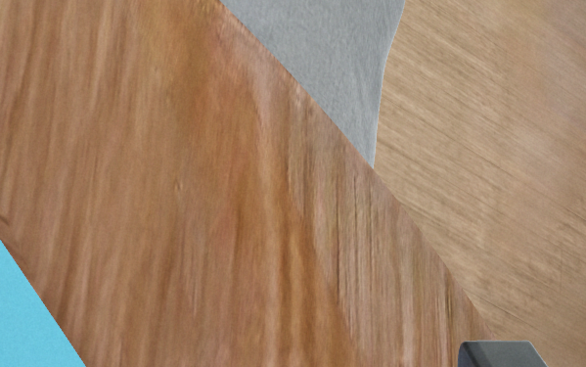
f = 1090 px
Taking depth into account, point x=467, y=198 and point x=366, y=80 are 0.7m apart.
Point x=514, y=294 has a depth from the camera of 1.9m.
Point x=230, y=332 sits 0.3m from the camera.
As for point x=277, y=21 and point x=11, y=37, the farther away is point x=277, y=21.
